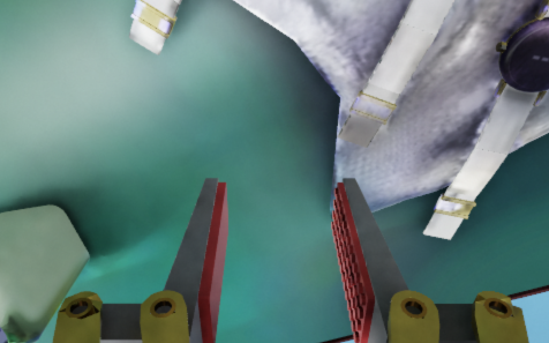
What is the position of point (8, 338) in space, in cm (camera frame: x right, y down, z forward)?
(-15.1, 9.5, 24.6)

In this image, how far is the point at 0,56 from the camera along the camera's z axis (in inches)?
9.73

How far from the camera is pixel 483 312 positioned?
0.10 metres

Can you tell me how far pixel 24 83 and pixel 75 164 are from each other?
0.06 metres

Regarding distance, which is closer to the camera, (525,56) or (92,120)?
(525,56)

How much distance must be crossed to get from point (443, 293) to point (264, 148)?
0.17 m

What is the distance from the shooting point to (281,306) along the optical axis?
33.6cm

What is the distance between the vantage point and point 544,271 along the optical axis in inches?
11.71

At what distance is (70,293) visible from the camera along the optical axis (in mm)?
349

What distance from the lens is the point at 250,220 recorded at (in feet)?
0.97

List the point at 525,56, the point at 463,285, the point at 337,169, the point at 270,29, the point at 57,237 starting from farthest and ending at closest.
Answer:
the point at 463,285 > the point at 57,237 > the point at 337,169 > the point at 270,29 > the point at 525,56

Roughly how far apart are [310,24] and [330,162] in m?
0.09

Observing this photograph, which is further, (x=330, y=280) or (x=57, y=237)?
(x=330, y=280)

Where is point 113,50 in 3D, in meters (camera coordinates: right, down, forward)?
(-0.090, -0.067, 0.240)

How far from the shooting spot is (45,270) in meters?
0.27

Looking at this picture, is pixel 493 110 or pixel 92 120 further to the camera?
pixel 92 120

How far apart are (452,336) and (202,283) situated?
0.06 meters

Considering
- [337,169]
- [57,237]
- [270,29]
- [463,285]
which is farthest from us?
[463,285]

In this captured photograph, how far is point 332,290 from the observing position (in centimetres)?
32.3

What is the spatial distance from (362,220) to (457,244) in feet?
0.59

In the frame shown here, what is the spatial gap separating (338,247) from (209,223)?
0.05 metres

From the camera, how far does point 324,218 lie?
28.9cm

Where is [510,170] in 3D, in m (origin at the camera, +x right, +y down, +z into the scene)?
(0.139, -0.001, 0.260)
